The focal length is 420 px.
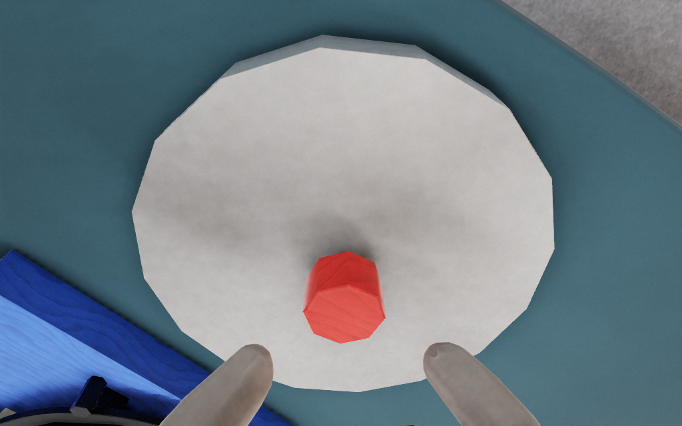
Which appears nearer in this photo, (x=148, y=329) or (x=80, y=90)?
(x=80, y=90)

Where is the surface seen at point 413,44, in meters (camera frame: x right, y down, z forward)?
(0.024, -0.057, 0.141)

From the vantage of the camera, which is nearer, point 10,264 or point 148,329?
point 10,264

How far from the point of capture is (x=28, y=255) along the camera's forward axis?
19.0 centimetres

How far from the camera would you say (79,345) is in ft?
0.617

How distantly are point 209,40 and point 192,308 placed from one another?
0.106 metres

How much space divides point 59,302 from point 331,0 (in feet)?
0.572

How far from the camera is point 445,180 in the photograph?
0.144 meters

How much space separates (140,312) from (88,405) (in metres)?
0.044

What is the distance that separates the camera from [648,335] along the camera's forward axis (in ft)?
0.709

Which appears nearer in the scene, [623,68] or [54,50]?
[54,50]

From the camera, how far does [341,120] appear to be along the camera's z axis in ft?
0.435

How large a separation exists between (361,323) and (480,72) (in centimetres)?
9.6

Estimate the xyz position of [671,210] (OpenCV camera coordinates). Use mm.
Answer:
(139, -1, 176)

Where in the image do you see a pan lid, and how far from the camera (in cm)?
(303, 189), 14.6 cm

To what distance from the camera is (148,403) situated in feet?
0.691

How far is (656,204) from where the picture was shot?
0.175 meters

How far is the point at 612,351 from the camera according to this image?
0.223 m
